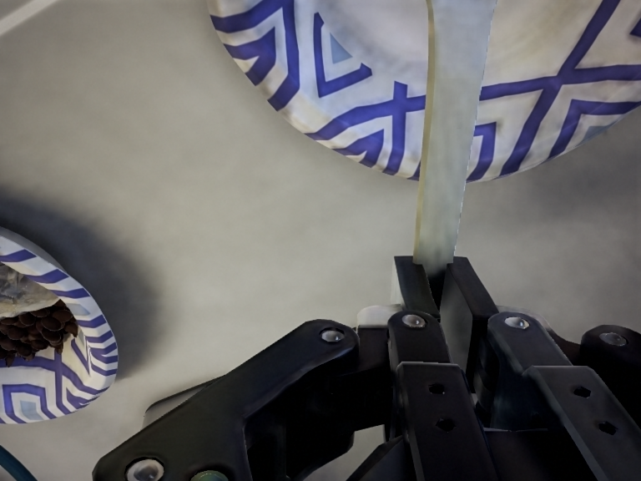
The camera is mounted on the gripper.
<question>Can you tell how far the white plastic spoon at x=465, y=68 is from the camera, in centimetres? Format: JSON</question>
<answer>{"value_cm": 13.3}</answer>
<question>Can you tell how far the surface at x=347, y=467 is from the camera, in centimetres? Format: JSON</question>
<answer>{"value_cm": 26.7}</answer>
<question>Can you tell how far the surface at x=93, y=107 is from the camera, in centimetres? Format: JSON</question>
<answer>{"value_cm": 23.1}</answer>
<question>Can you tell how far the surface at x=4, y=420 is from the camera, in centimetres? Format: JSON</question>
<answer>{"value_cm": 32.2}</answer>
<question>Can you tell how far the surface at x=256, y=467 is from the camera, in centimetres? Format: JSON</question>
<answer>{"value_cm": 10.9}</answer>
